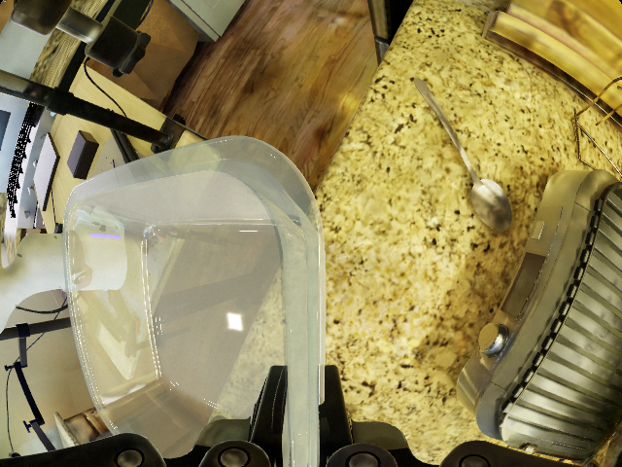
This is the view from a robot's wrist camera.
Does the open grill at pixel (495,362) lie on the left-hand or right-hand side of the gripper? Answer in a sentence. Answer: The lateral correction needed for the open grill at pixel (495,362) is to the right.
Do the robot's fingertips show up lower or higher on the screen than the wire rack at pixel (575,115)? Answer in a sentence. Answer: In the picture, the robot's fingertips appear lower than the wire rack at pixel (575,115).
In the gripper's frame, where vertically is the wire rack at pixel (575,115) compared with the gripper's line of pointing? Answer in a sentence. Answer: The up/down offset of the wire rack at pixel (575,115) from the tool axis, in the gripper's frame, is 20 cm up.
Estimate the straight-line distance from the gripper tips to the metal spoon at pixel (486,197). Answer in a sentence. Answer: The metal spoon at pixel (486,197) lies roughly 28 cm from the fingertips.
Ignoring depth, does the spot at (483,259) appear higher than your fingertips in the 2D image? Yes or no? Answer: Yes.
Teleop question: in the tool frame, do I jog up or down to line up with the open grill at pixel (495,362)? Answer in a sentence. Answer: In the gripper's frame, pointing straight at the open grill at pixel (495,362) requires the gripper to move down.
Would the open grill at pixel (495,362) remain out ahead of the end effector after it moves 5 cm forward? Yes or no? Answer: Yes.
